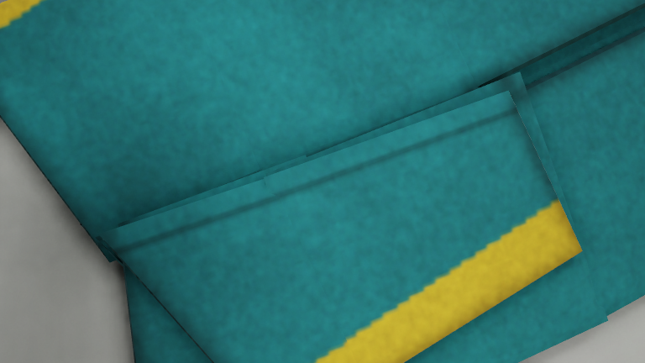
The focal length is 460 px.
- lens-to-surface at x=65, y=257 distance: 14.1 centimetres
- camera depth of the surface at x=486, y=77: 14.2 centimetres
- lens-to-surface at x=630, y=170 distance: 14.4 centimetres
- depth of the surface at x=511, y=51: 14.2 centimetres
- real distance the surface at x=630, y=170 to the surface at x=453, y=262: 6.6 centimetres
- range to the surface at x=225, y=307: 12.5 centimetres
